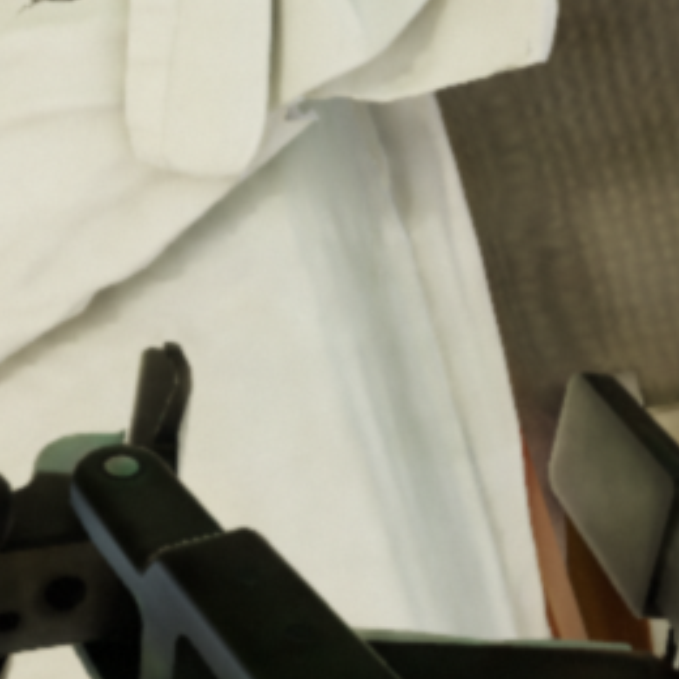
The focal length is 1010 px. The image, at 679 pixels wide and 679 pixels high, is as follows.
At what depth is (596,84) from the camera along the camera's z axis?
1.072 m

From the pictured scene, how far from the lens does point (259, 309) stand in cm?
46.7

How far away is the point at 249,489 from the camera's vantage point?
0.492m

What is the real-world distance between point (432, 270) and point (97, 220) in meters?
0.244

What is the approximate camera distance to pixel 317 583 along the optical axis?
512 mm

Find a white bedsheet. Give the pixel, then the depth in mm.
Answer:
(50, 178), 387 mm

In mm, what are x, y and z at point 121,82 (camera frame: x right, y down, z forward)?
(-84, -99, 377)

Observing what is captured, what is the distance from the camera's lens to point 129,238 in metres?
0.406

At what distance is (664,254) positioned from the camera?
3.741 ft

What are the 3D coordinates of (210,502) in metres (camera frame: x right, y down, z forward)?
(-0.065, 0.080, 0.494)

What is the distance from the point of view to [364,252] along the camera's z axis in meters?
0.514

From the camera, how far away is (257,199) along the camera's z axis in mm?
451

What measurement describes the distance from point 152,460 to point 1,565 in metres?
0.021

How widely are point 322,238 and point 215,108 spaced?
0.119m
